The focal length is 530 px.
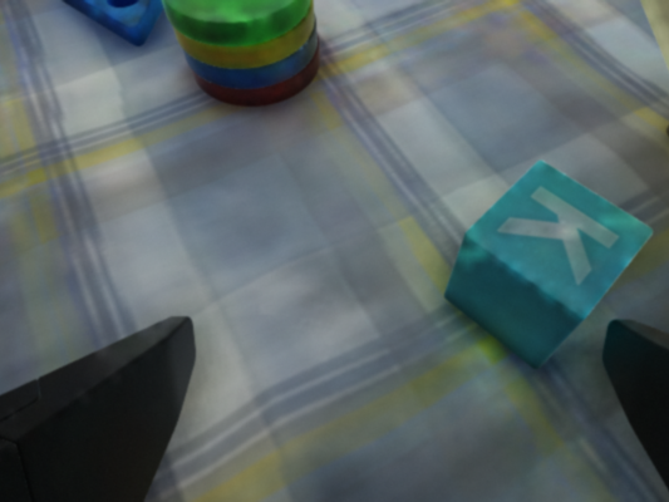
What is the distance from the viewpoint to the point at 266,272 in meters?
0.141

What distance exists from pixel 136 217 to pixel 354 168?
0.064 m

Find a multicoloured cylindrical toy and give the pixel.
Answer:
(249, 58)

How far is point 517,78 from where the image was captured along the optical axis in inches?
7.06

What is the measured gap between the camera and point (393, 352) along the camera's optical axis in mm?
129

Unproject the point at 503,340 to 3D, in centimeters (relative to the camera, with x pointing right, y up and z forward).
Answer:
(4.1, -2.2, 12.7)

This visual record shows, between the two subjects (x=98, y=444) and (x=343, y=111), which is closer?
(x=98, y=444)

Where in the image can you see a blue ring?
[304, 54]

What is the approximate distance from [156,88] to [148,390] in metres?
0.121

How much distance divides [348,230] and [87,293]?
7.0cm

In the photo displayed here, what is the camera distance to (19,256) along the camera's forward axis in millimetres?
145

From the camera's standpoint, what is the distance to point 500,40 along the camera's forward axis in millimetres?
190

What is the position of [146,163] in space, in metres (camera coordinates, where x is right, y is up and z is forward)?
(-0.057, 0.026, 0.163)

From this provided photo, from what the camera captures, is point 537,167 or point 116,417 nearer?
point 116,417

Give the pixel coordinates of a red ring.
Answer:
(232,96)

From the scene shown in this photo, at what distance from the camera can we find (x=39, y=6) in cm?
20.5

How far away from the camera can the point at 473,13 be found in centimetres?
19.9

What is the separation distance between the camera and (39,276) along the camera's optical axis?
0.142 meters

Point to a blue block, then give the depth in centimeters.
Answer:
[544, 281], 10.4 centimeters

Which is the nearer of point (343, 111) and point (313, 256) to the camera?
point (313, 256)

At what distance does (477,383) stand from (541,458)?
0.068 feet
